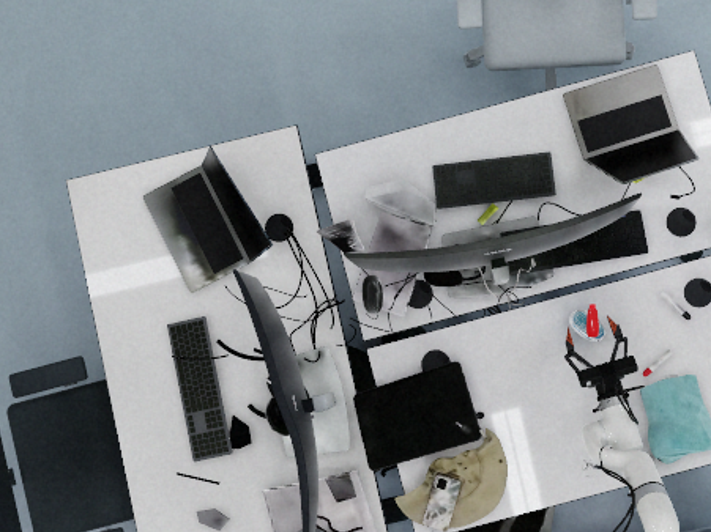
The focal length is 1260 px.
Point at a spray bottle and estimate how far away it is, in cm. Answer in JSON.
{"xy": [591, 321], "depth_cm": 357.1}
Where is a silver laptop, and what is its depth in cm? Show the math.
Location: (623, 133)
Edges: (578, 144), (673, 112)
Span in the image = √((673 − 578)² + (144 − 112)²) = 100 px
Physical span ≈ 30.4 cm
Distance from the camera = focal length × physical span / span in the image = 1260 × 30.4 / 100 = 383.0 cm
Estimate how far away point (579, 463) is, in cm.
380.3
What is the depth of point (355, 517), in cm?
385.7
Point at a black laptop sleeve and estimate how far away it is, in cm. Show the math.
Location: (402, 432)
Edges: (361, 431), (471, 399)
Span in the image = √((471 − 361)² + (431 − 399)²) = 115 px
Physical span ≈ 34.6 cm
Distance from the camera = focal length × physical span / span in the image = 1260 × 34.6 / 115 = 379.1 cm
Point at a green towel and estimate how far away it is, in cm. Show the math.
Location: (683, 428)
Edges: (663, 379), (688, 454)
Span in the image = √((688 − 663)² + (454 − 379)²) = 79 px
Physical span ≈ 23.6 cm
Distance from the camera = focal length × physical span / span in the image = 1260 × 23.6 / 79 = 376.4 cm
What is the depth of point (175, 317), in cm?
397.5
